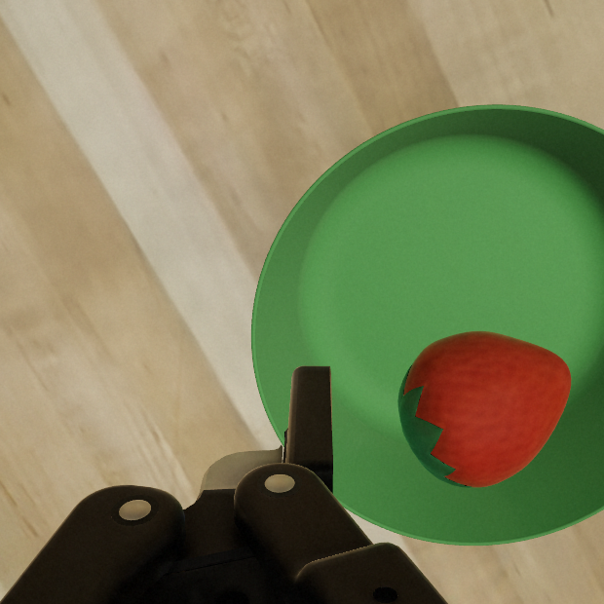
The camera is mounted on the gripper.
<question>depth of the red strawberry @ (x=478, y=440)
Use a full sentence.</question>
<answer>Seen from the camera, the red strawberry @ (x=478, y=440) lies at a depth of 23.1 centimeters.</answer>
<question>Which of point (x=434, y=400) and point (x=325, y=586) is at the greater distance from the camera? Use a full sentence.</question>
<answer>From the camera's viewpoint, the farther of point (x=434, y=400) and point (x=325, y=586) is point (x=434, y=400).</answer>
<question>Between the red strawberry @ (x=478, y=440) and point (x=34, y=245), what's the distance? Tell me briefly.</question>
<answer>Straight-line distance, the red strawberry @ (x=478, y=440) to point (x=34, y=245): 14.6 centimeters.</answer>
<question>What's the camera's distance to point (x=197, y=411)? Use a full sentence.</question>
<answer>The depth at point (x=197, y=411) is 28.4 centimeters.</answer>
<question>Point (x=318, y=535) or point (x=34, y=245), which one's closer? Use a full sentence.</question>
<answer>Depth-wise, of point (x=34, y=245) and point (x=318, y=535), the nearer is point (x=318, y=535).</answer>
